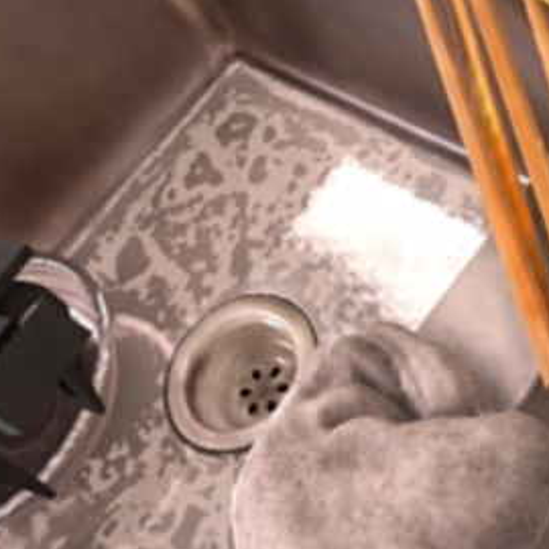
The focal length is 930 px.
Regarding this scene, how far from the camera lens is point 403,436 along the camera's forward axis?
0.944ft

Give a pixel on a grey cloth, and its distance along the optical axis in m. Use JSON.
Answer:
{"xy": [393, 499], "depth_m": 0.279}

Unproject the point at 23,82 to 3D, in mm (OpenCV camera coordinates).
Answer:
(-180, -142, 700)

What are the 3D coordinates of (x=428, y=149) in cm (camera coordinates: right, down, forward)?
(11.1, -9.1, 66.1)

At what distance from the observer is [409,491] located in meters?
0.277

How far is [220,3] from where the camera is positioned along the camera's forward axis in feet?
2.453

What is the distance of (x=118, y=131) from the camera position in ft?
2.533

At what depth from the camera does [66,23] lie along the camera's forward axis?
0.699m

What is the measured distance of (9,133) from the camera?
0.712 m

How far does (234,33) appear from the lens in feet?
2.575

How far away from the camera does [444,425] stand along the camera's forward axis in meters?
0.286
